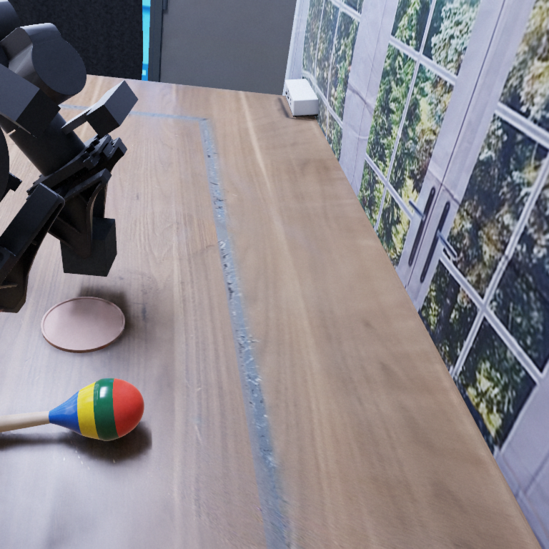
distance the dark block near 106,232 to the pink round coaster near 73,331:
12.1 centimetres
the striped maraca near 112,409 depth:
51.3 centimetres
real distance the striped maraca near 112,409 to the white box near 294,91:
103.1 centimetres
viewer distance to the pink round coaster near 73,331:
65.0 centimetres
farther from viewpoint the dark block near 106,232 vs the white box near 294,91:
the white box
